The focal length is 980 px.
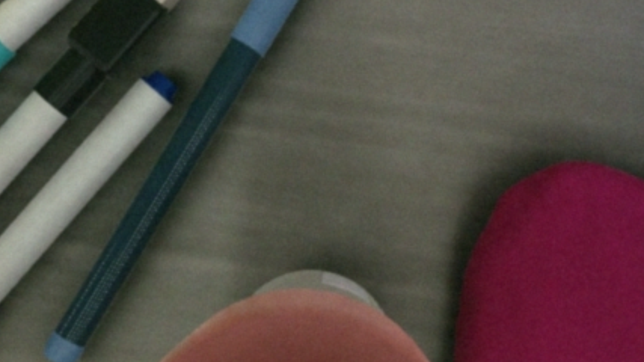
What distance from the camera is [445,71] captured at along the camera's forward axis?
9.46 inches

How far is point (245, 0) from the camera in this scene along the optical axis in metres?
0.242

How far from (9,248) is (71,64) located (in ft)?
0.147

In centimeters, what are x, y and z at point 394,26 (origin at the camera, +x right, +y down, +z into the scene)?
(1.8, -3.8, 24.1)

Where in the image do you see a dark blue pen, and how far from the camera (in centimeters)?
[136,216], 22.9 centimeters

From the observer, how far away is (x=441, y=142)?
239 mm

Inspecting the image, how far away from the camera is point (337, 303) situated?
0.125m

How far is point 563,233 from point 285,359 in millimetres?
112

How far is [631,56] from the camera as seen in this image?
0.788ft

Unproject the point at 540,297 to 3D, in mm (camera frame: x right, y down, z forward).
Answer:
(47, 25, 210)

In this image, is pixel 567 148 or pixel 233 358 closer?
pixel 233 358

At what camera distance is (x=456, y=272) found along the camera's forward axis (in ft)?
0.780

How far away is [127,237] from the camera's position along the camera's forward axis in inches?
9.02

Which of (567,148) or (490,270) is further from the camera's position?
(567,148)

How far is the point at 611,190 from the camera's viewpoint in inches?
8.36

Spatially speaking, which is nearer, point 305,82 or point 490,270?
point 490,270

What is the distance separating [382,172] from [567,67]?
0.053 metres

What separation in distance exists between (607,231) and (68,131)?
12.9 cm
